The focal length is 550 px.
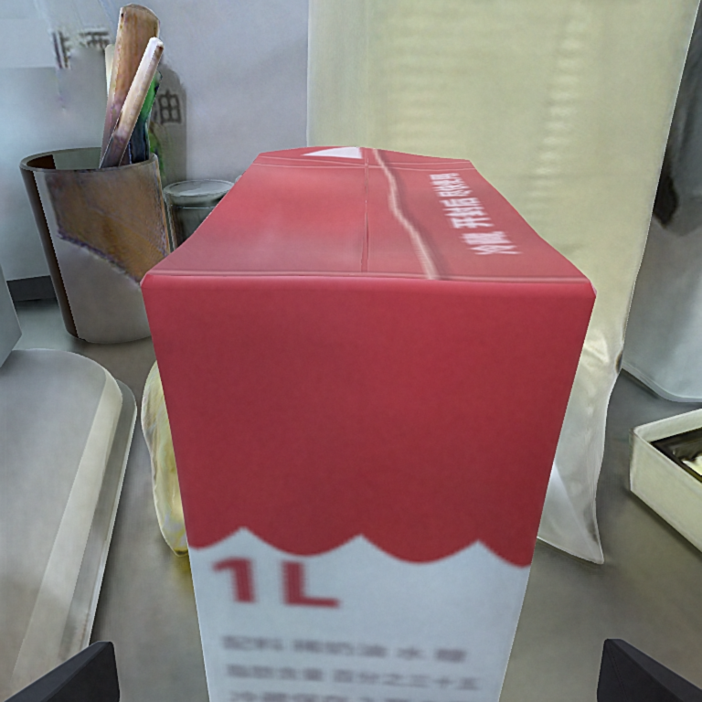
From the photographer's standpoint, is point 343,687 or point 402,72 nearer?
point 343,687

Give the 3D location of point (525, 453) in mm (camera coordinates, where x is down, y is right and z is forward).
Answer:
(15, 25, 80)

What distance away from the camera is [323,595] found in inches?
3.80

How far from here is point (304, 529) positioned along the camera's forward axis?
8.9 centimetres

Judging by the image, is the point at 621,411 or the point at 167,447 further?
the point at 621,411

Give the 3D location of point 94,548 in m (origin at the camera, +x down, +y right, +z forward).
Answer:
(0.093, -0.120, 0.257)

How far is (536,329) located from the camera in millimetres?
71

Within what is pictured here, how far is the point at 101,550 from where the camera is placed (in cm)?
25.8

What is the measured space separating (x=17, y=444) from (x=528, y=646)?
25.3 cm

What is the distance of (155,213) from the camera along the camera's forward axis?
0.440m

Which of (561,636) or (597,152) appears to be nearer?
(561,636)

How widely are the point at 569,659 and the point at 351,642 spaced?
0.565 feet

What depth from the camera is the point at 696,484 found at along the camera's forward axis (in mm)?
265

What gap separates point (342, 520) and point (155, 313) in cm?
4.3

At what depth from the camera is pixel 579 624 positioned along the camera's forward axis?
243 millimetres

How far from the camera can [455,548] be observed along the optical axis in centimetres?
8.9

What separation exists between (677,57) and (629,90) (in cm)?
2.9

